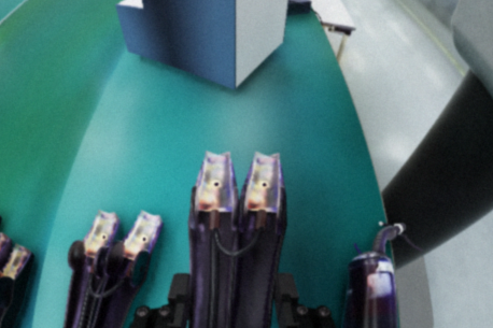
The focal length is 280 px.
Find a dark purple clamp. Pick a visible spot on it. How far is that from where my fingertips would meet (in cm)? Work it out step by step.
Where the fingertips would meet: pixel (232, 285), depth ≈ 13.9 cm
Dark purple clamp: pixel (226, 287), depth ≈ 14.8 cm
Forward = object depth − fingertip depth = 14.8 − 13.9 = 0.9 cm
Right of the fingertips ≈ -0.3 cm
Down from the fingertips ≈ 0.5 cm
Distance = √(forward² + right² + down²) = √(0.9² + (-0.3)² + 0.5²) = 1.1 cm
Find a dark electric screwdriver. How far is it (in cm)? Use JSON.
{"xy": [374, 301], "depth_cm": 14.8}
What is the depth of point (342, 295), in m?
0.19
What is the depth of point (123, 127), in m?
0.28
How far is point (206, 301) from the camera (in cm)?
14.4
